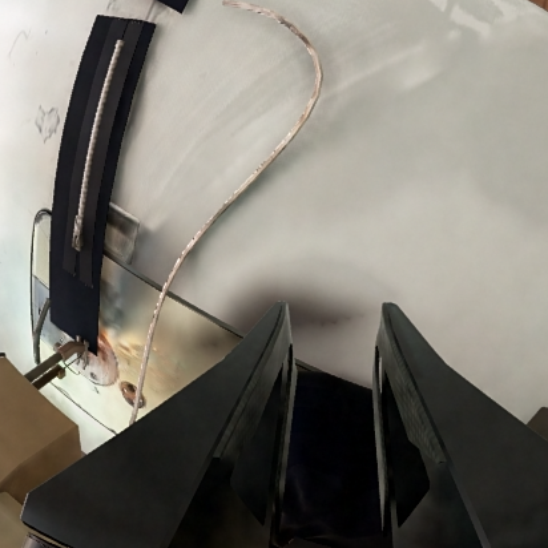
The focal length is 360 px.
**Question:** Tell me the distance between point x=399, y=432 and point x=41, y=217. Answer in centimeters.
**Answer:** approximately 27.1cm

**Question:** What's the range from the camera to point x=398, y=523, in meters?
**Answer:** approximately 0.068m

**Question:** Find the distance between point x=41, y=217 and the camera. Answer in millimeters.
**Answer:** approximately 235mm

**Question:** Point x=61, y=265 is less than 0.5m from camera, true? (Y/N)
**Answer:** Y

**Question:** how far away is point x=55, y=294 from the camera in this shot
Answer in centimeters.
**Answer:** approximately 25.5cm

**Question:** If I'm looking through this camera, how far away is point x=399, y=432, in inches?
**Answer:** approximately 3.2in

